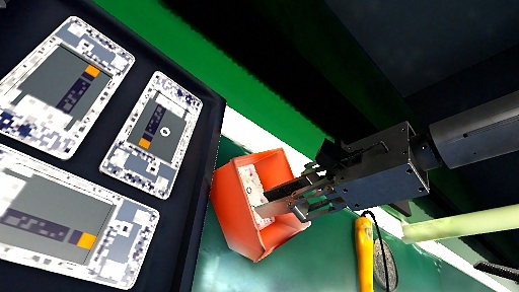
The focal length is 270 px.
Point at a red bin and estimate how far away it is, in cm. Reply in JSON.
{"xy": [228, 180], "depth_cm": 35.9}
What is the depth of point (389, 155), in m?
0.271
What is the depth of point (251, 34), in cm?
70.4
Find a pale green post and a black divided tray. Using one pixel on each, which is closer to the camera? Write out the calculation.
Pale green post: at (490, 224), depth ~ 69.9 cm
Black divided tray: at (167, 265), depth ~ 28.8 cm
Comparison: 28.8 < 69.9
Answer: black divided tray
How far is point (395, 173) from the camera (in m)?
0.254
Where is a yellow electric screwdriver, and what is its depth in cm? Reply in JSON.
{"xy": [367, 237], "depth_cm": 61.0}
